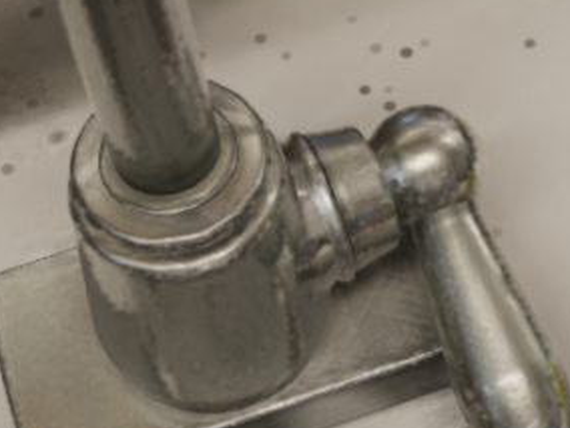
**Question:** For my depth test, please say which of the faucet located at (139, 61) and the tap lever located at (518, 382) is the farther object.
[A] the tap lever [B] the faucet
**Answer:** A

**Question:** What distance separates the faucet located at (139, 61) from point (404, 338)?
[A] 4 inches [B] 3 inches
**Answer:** A

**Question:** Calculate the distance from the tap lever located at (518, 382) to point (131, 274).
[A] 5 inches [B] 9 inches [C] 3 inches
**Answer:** C

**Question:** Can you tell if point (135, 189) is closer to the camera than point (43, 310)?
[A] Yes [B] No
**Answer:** A

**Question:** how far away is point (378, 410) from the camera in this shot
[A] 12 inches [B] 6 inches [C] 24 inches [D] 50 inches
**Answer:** A

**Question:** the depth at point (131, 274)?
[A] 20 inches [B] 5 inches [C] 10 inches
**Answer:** C

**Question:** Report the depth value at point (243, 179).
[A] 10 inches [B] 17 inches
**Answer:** A

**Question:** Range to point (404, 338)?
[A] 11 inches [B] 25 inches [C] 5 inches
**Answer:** A

